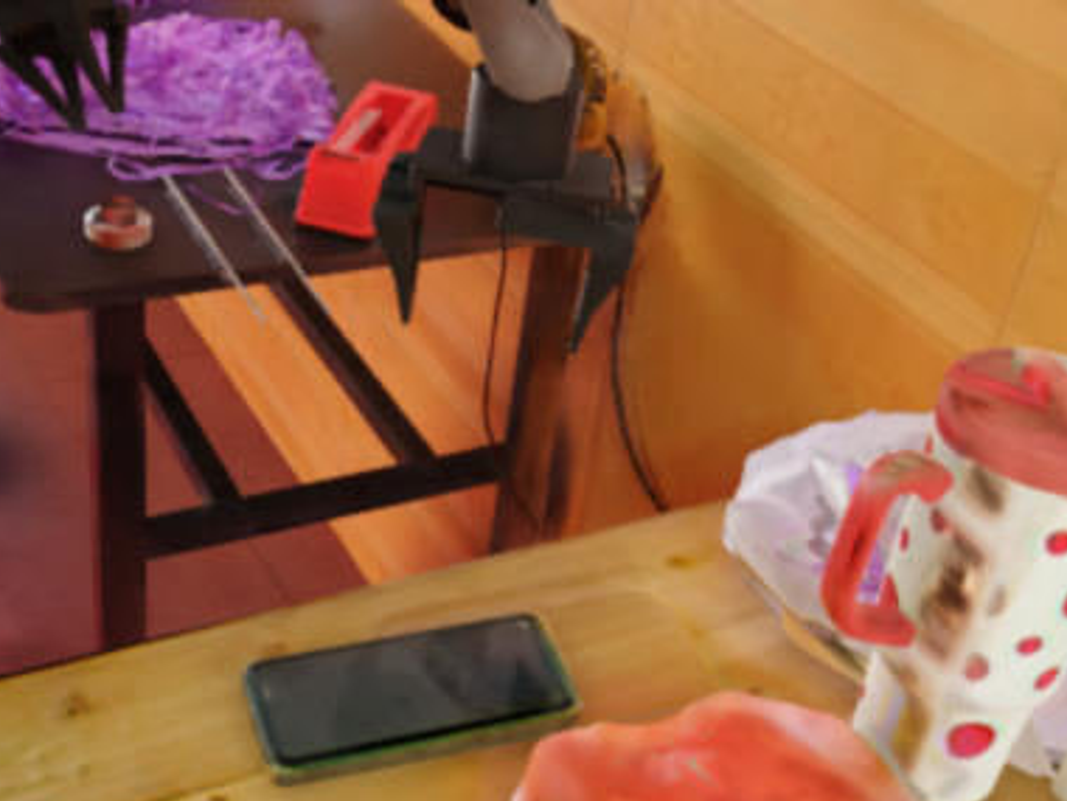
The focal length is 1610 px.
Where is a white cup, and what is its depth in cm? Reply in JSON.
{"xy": [967, 543], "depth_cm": 72.5}
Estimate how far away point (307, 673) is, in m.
0.830
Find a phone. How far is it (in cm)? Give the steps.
Location: (321, 720)
Opposite edges: (250, 728), (566, 667)
Apparent span = √((566 - 250)² + (728 - 667)²) = 322 px
Physical span ≈ 17.0 cm
Distance = focal length · physical span / apparent span = 1610 · 17.0 / 322 = 85.0 cm
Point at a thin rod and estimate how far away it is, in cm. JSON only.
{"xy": [214, 251], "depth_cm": 116.0}
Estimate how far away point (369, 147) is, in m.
1.281
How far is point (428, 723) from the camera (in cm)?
81.2
